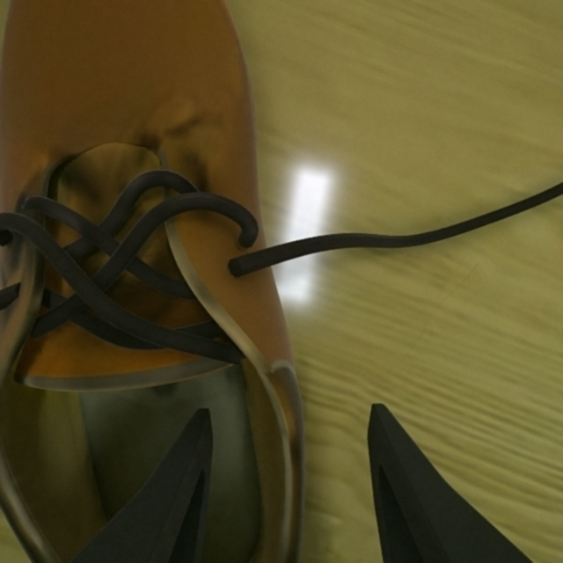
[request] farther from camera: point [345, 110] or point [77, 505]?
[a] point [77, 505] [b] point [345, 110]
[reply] [b]
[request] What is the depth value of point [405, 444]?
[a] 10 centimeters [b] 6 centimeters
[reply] [a]
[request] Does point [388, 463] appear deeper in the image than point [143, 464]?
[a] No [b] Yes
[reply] [a]
